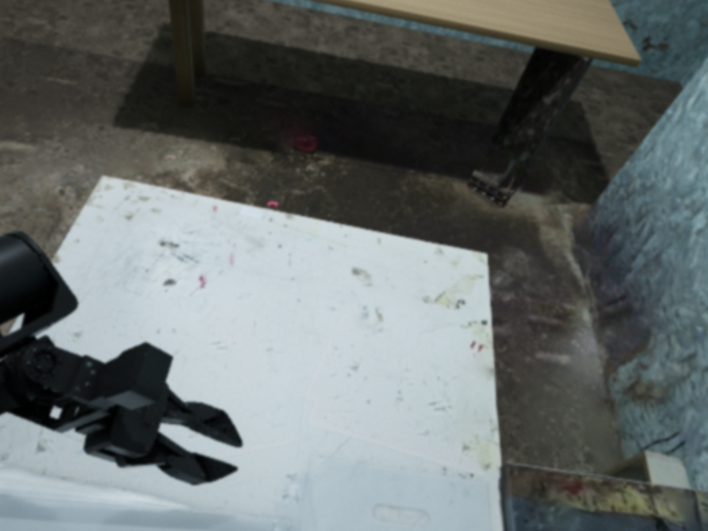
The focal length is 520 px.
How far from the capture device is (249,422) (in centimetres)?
78.6

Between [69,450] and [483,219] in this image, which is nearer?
[69,450]

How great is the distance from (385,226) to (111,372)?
1.69m

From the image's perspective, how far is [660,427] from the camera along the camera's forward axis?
1.52m

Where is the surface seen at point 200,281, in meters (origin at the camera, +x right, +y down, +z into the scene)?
(-0.270, 0.028, 0.919)

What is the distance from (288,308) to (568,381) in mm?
1286

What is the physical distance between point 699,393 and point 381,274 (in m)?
1.02

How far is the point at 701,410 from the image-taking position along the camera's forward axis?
1.38m

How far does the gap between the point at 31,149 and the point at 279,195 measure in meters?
0.96

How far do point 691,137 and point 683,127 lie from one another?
0.207 feet

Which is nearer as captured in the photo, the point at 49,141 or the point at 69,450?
the point at 69,450

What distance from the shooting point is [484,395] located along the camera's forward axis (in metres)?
0.88

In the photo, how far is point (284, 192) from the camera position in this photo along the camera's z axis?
2115mm

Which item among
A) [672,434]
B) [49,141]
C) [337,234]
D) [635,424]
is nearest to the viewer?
[337,234]

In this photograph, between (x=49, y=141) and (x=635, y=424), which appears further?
(x=49, y=141)

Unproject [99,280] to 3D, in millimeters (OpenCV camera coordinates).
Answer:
(-431, 25, 885)

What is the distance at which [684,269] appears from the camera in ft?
5.07

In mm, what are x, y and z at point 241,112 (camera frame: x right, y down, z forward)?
(-511, -693, 2364)

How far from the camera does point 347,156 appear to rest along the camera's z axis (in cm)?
231.7

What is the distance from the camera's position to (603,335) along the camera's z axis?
6.216 feet

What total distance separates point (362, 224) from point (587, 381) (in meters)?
1.00

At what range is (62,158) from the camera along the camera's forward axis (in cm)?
201.6

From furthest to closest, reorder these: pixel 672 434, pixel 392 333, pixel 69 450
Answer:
1. pixel 672 434
2. pixel 392 333
3. pixel 69 450
